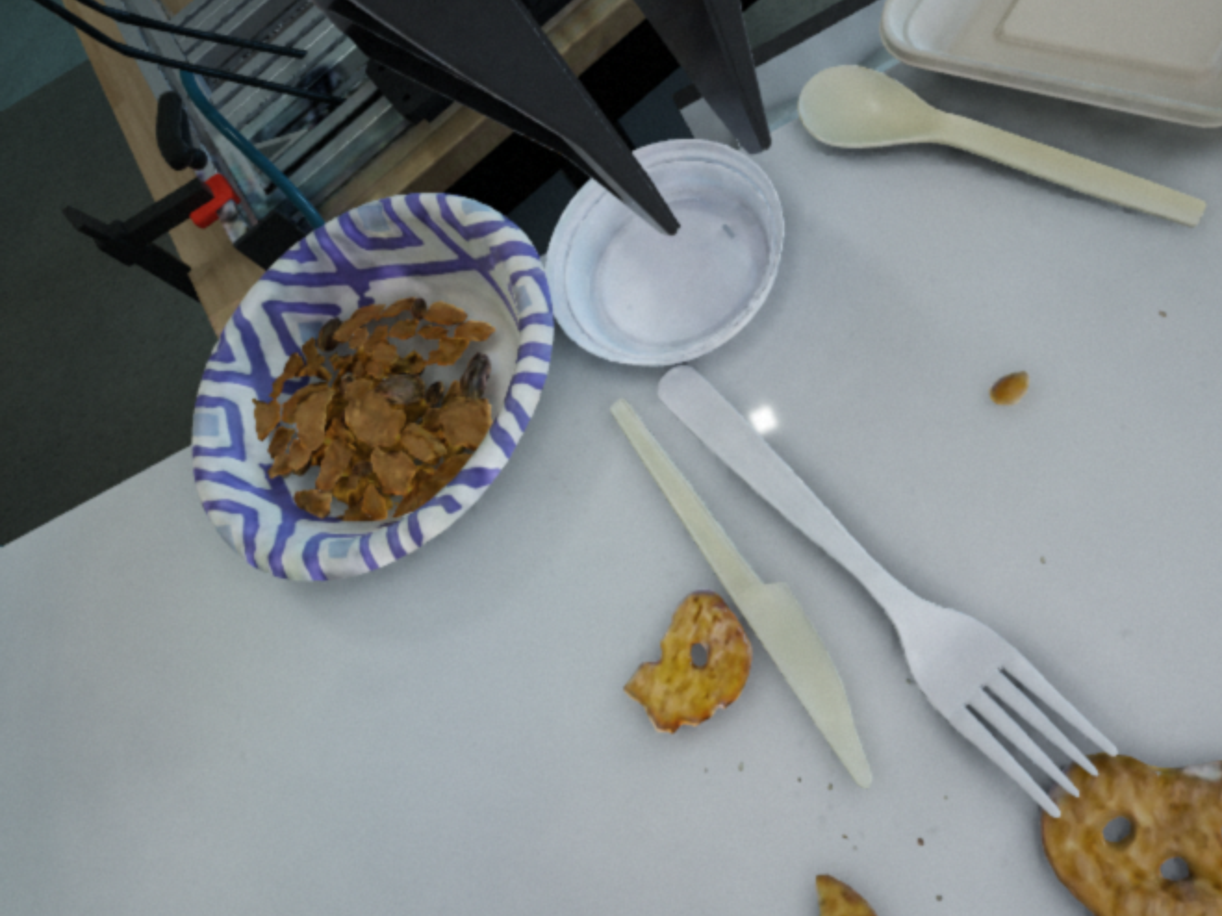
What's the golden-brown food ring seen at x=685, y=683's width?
4 cm
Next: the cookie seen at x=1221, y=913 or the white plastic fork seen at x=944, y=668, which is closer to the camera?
the cookie
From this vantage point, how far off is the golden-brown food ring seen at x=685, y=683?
27 cm
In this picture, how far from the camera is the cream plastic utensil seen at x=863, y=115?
34 cm
